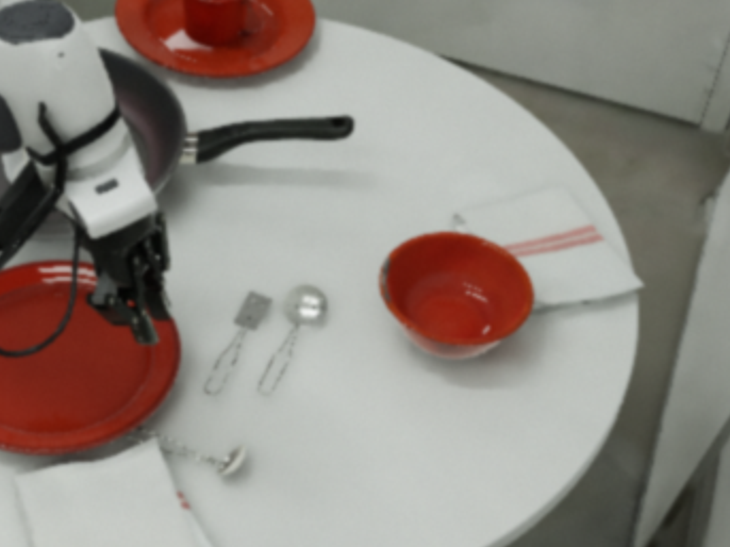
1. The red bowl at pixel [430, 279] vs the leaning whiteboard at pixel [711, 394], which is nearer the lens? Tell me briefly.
Looks like the red bowl.
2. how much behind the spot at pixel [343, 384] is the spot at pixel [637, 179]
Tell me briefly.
It's 4.6 feet deeper.
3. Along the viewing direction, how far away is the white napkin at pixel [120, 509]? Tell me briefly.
Maybe 4.6 feet.
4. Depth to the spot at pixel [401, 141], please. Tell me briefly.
The depth is 6.1 feet.
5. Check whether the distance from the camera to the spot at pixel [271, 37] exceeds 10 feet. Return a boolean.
false
